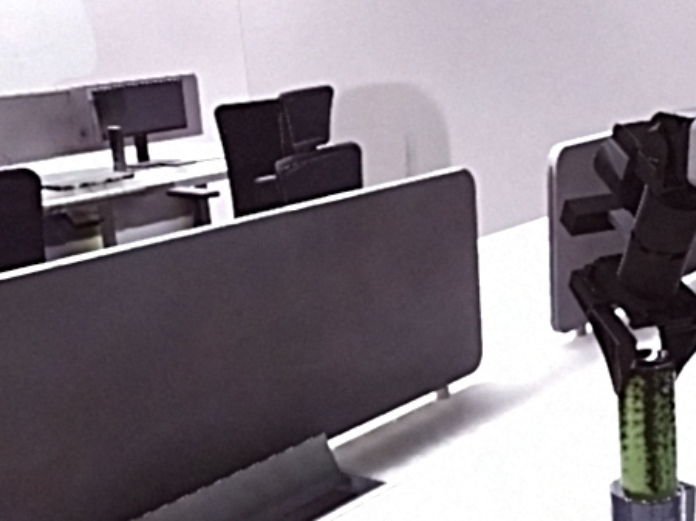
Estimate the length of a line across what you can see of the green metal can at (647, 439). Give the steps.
Actual span ≈ 14.9 cm
Opposite edges: (644, 348), (649, 500)
Span in the image = √((649 - 644)² + (500 - 348)²) = 152 px
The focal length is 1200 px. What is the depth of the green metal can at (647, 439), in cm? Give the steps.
Depth = focal length · actual span / span in the image = 1200 · 14.9 / 152 = 117.6 cm
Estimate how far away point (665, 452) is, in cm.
116.0
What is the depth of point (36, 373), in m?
1.243
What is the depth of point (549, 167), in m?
1.967
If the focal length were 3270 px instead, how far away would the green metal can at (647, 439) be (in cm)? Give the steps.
Depth = focal length · actual span / span in the image = 3270 · 14.9 / 152 = 320.5 cm
